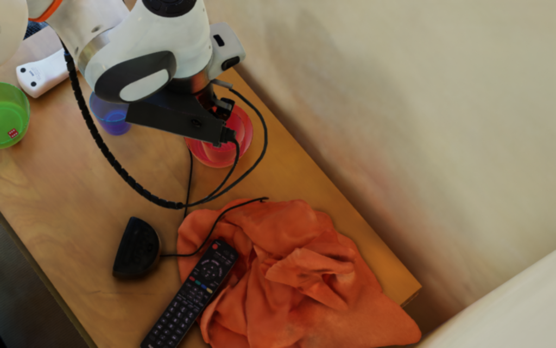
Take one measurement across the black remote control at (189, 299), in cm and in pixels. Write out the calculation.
Physical span ≈ 4.9 cm
Edge pixels: (178, 291), (202, 308)
Apparent span = √((202 − 178)² + (308 − 291)²) = 29 px
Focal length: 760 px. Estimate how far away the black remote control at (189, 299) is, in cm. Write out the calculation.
Distance = focal length × physical span / apparent span = 760 × 4.9 / 29 = 128.4 cm
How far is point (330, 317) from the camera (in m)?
1.165
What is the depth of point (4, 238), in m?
2.027
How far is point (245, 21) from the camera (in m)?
1.294
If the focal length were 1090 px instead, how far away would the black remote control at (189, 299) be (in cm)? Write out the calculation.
Distance = focal length × physical span / apparent span = 1090 × 4.9 / 29 = 184.2 cm
